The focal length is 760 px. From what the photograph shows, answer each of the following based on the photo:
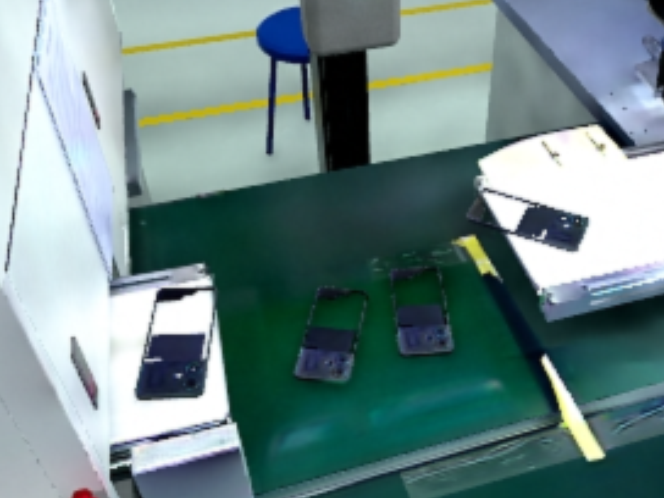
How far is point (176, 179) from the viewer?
2603 mm

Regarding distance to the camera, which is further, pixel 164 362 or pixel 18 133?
pixel 164 362

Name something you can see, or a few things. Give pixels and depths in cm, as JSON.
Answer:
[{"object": "cream slotted guide plate", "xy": [526, 162], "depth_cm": 116.9}, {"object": "long white flat platform", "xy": [640, 198], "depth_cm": 111.3}, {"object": "white machine belt", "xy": [216, 404], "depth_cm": 88.9}]

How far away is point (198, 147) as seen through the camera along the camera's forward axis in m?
2.727

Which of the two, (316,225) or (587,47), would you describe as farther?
(587,47)

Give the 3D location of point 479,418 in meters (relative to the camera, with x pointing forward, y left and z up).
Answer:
(0.979, -0.192, -0.220)

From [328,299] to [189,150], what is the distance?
1.704 meters

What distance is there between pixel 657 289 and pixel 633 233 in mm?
95

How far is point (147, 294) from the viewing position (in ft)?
3.332

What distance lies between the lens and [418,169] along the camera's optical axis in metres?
1.361

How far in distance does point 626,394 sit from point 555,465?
15.1 cm

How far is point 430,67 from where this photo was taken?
3.047 m

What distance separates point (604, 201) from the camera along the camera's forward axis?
3.654 ft

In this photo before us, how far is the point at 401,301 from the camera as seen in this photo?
1135mm

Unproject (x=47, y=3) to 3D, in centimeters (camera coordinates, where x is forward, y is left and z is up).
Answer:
(92.9, 33.1, 28.8)

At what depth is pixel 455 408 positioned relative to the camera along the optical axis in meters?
0.993

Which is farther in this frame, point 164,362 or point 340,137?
point 340,137

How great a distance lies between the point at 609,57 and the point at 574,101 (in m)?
0.121
